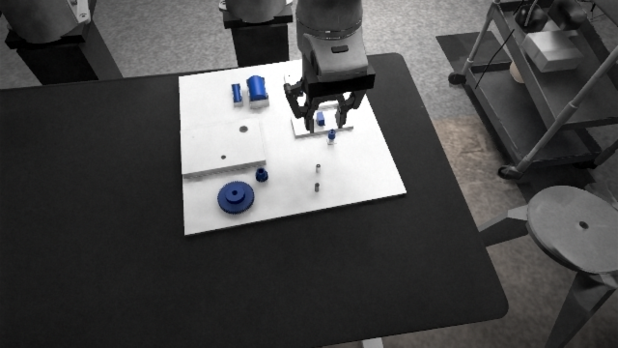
The estimated depth of the spot at 441,83 from the camera is 1.92 m.
In camera coordinates, the large blue gear seen at 228,200 has a depth of 0.63 m.
The distance between the lens and the large blue cylinder seen at 258,84 is 0.76 m.
